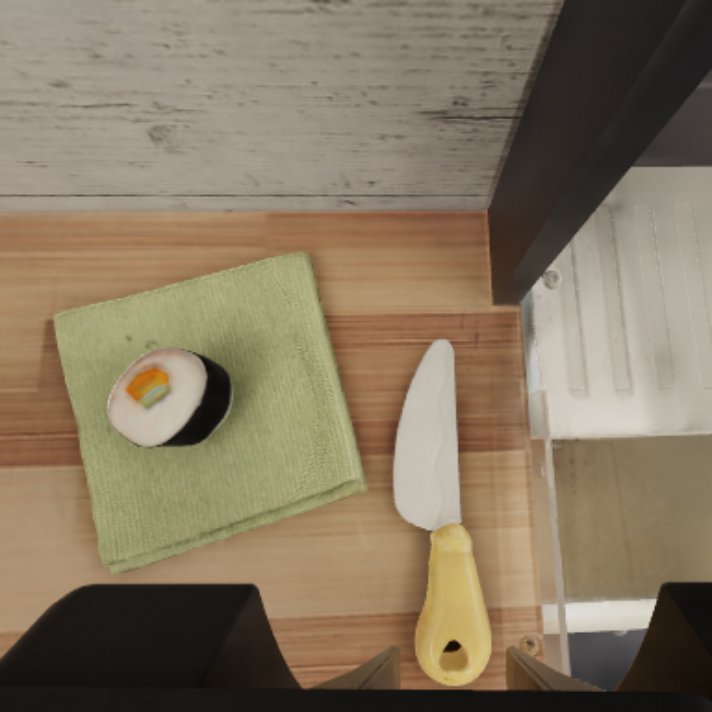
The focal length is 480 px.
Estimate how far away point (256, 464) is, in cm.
18.9
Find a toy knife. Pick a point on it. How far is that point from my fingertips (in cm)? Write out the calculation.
Where the fingertips would meet: at (453, 659), depth ≈ 14.1 cm
Toy knife: at (418, 479), depth ≈ 18.9 cm
Ahead = object depth - fingertip depth = 18.9 - 14.1 = 4.8 cm
Right of the fingertips ≈ -1.1 cm
Down from the fingertips ≈ -4.0 cm
Straight-line distance = √(ahead² + right² + down²) = √(4.8² + (-1.1)² + (-4.0)²) = 6.3 cm
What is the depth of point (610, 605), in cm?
26.3
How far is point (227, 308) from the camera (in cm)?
20.0
